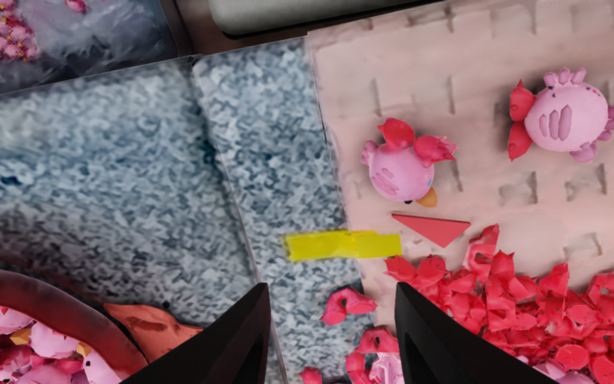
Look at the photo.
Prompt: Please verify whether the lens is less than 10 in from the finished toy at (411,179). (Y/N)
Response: Y

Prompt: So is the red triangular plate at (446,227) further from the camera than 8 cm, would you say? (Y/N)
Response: Y

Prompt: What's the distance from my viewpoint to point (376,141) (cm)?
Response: around 17.7 cm

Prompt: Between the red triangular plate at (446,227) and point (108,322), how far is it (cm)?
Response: around 19.9 cm

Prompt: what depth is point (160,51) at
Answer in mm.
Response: around 839 mm

